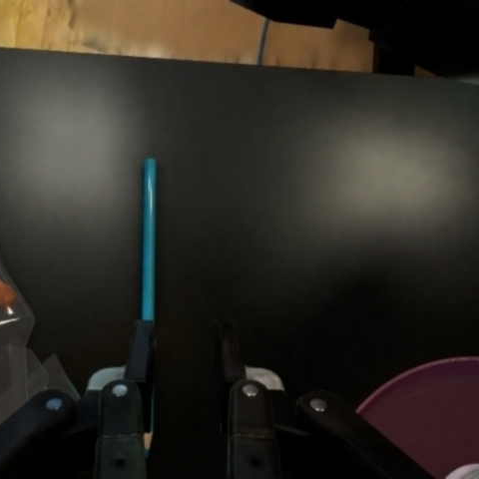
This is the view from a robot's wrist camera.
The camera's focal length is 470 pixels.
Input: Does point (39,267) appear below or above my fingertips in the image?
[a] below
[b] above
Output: b
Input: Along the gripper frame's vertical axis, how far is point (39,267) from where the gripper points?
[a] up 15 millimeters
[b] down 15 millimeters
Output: b
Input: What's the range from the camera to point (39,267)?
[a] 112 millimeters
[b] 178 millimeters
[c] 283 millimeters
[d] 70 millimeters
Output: c
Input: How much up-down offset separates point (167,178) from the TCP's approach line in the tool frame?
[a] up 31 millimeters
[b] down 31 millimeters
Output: a
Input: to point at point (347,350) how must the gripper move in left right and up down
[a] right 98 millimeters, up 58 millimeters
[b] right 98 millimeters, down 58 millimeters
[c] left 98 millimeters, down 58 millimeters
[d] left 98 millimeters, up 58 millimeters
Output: b
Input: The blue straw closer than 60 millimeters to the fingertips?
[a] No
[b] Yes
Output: a
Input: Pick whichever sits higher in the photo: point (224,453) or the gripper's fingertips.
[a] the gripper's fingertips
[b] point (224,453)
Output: a
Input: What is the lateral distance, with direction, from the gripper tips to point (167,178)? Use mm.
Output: Left 9 millimeters.
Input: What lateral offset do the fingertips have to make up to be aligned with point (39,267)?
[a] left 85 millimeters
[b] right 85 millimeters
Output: a
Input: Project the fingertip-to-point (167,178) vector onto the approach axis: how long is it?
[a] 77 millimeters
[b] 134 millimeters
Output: b
